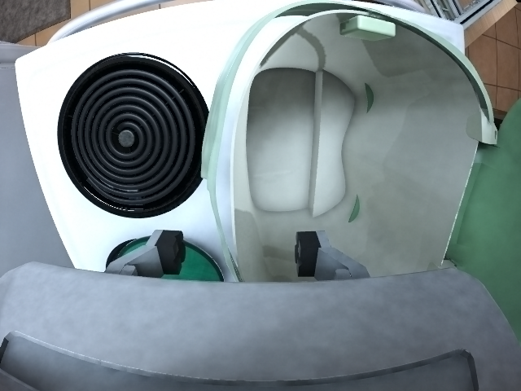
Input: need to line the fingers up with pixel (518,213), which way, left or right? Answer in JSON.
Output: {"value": "right"}
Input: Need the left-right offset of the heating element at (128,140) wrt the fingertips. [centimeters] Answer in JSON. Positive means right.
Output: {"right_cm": -17.0}
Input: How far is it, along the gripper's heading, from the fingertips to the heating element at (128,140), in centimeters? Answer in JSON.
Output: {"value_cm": 21.7}
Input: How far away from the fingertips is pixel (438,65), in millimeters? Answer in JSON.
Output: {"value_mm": 193}
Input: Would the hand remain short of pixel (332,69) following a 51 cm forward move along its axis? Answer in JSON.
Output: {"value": false}
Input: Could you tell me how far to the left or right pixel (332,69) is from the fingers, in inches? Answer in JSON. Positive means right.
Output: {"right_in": 3.9}
